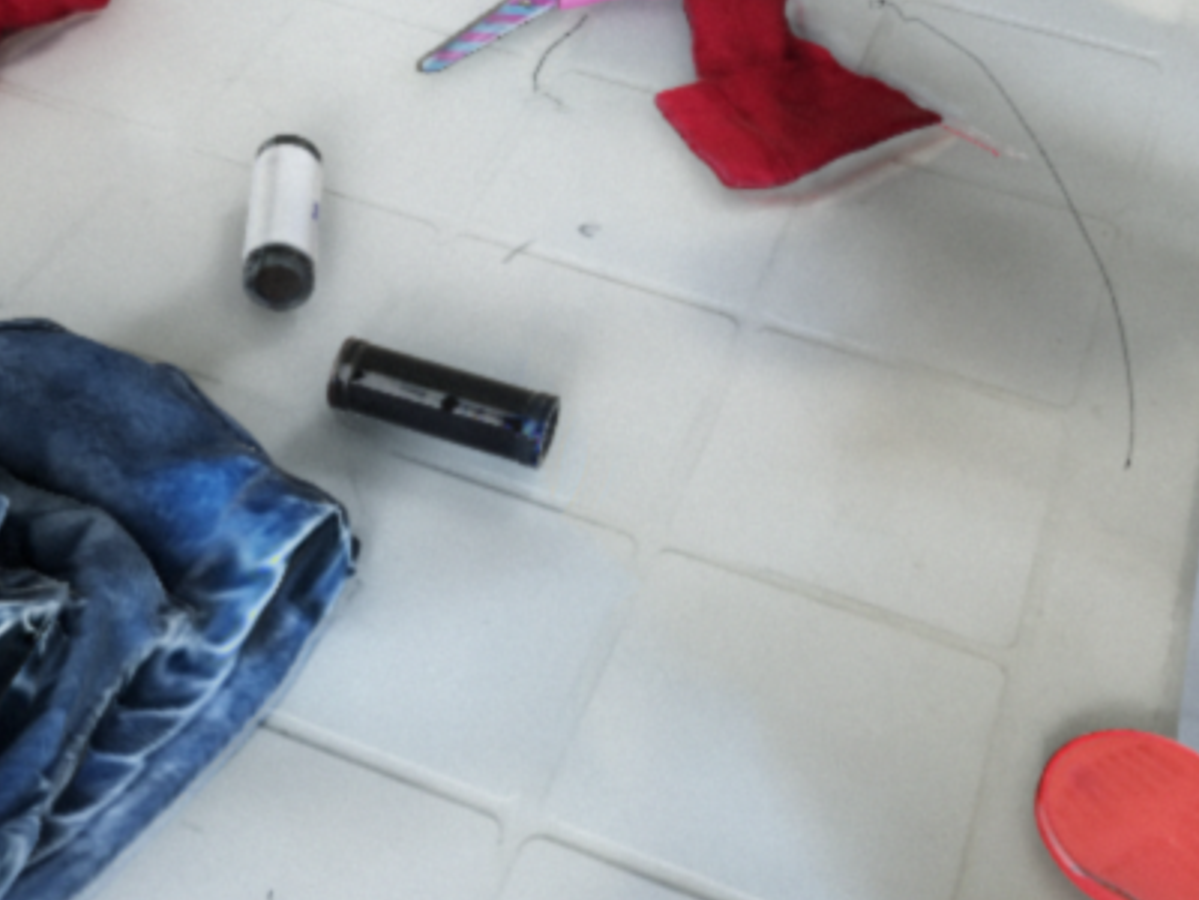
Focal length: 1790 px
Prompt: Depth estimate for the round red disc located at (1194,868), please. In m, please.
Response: 0.382

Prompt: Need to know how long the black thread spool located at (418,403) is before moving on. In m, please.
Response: 0.059

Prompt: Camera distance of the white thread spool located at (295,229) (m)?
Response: 0.493

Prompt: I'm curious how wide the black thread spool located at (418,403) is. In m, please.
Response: 0.019

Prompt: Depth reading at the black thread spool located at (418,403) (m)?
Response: 0.453

